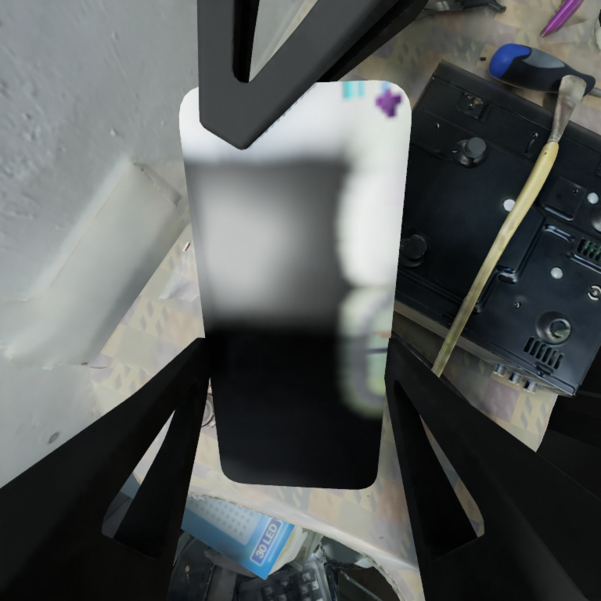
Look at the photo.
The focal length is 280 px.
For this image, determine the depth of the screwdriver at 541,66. 25.0 cm
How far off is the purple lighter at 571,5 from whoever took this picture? 25.3 cm
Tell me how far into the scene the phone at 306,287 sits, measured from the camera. 10.0 cm
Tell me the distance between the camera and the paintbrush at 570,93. 23.1 cm
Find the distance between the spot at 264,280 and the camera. 10.0 cm
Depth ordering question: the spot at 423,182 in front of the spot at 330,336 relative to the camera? No
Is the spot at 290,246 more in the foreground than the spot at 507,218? Yes
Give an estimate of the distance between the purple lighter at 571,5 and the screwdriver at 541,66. 6.4 cm
